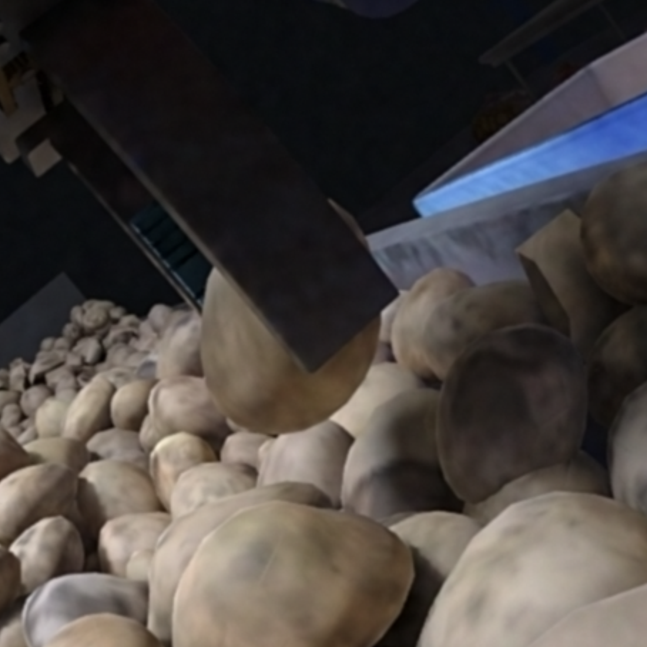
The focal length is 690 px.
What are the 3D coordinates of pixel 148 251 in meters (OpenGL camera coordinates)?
(-0.045, 0.019, -0.177)

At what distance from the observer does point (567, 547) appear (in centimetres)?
10.3

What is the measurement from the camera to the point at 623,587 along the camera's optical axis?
0.094 m

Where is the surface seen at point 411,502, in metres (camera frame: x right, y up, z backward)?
(0.024, -0.047, -0.181)

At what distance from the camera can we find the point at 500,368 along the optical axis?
0.154 meters

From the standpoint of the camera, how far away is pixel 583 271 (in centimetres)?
19.8

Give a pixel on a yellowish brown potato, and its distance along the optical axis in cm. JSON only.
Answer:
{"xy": [261, 559], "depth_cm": 11.1}

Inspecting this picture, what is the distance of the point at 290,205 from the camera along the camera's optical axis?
12.1 centimetres

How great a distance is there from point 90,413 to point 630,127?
13.83 inches

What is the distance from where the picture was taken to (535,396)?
14.8 cm

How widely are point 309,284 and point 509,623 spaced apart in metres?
0.066

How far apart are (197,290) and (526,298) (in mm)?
122

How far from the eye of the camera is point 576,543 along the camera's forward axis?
4.07 inches

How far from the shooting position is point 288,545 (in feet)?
0.368
